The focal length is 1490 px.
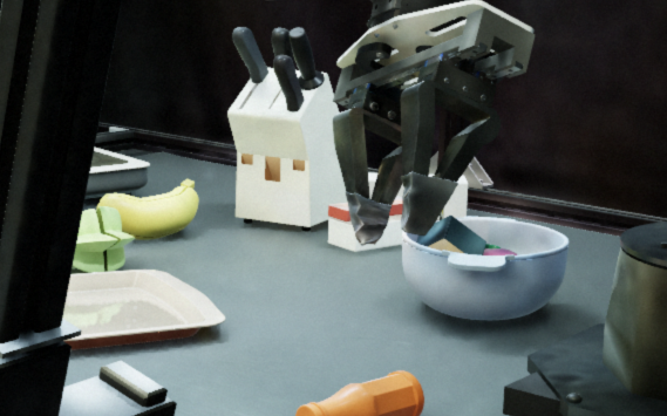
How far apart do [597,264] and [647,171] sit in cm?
14.6

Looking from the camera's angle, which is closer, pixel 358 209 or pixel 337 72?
pixel 358 209

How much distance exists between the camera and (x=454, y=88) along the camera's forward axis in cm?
80.1

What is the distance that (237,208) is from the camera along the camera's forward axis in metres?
1.322

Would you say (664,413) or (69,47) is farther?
(664,413)

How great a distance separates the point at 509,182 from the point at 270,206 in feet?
0.830

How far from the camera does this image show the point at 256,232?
1.296m

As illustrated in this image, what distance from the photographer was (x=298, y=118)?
125.6cm

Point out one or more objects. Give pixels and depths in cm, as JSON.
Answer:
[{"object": "knife", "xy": [258, 72], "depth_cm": 129.7}, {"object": "toy star fruit", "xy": [113, 223], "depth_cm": 115.2}, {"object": "bowl", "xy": [457, 286], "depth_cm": 101.7}]

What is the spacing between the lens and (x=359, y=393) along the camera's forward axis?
2.646 feet

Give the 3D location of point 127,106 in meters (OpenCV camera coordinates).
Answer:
(-0.239, -0.118, 1.725)

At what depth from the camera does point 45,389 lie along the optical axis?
39.3 cm

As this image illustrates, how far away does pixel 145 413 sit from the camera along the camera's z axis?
0.434 m

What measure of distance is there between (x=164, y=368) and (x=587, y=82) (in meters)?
0.585

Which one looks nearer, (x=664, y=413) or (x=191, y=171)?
(x=664, y=413)

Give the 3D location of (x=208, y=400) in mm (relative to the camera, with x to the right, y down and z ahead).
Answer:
(-73, 112, 867)

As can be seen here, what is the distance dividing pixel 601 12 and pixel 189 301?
0.515 metres

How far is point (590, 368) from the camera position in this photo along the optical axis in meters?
0.834
